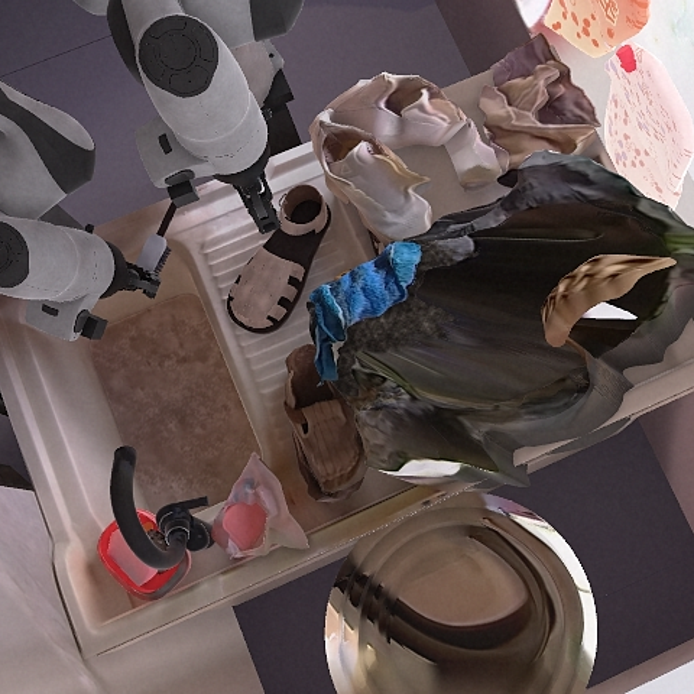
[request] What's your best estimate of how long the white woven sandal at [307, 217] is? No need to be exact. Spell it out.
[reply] twenty-four centimetres
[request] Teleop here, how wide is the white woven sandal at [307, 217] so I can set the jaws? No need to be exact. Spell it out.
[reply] nine centimetres
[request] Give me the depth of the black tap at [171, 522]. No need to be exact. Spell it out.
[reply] one hundred twenty-eight centimetres
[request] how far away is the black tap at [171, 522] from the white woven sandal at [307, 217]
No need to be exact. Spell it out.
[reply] fifty centimetres
